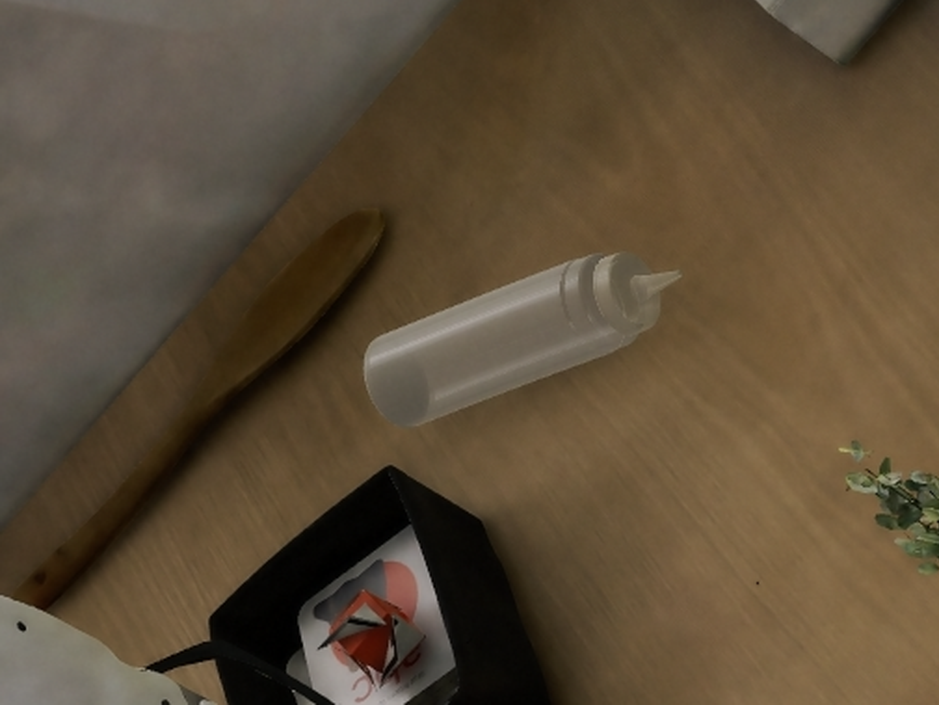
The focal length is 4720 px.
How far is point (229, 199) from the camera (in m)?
2.637
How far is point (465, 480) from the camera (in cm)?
242.3
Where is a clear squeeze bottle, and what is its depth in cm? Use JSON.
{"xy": [454, 369], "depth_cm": 240.1}
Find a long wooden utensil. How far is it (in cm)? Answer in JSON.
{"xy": [300, 298], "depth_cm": 256.2}
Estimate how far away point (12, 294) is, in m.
2.610
